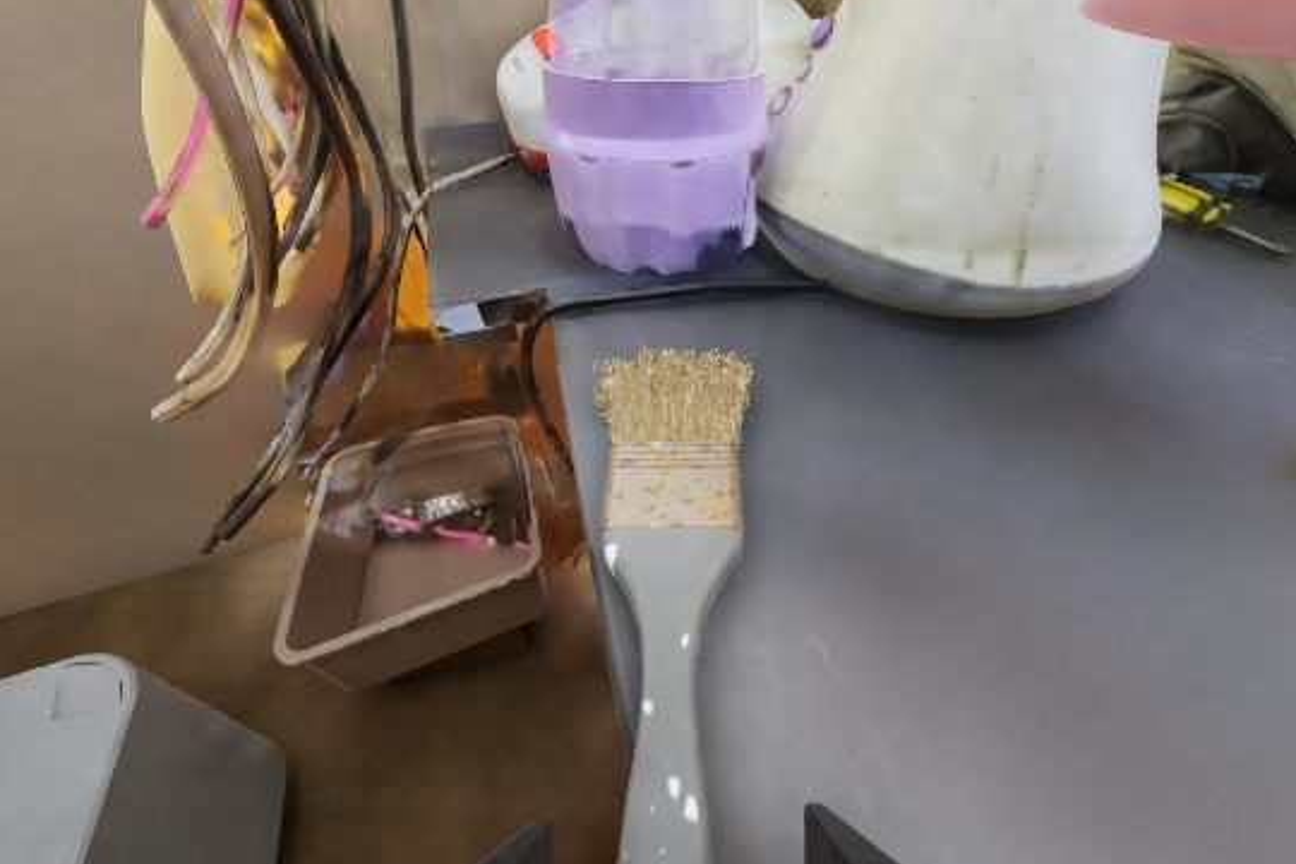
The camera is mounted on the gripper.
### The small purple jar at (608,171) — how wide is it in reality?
approximately 98 millimetres

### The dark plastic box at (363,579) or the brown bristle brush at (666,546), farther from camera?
the dark plastic box

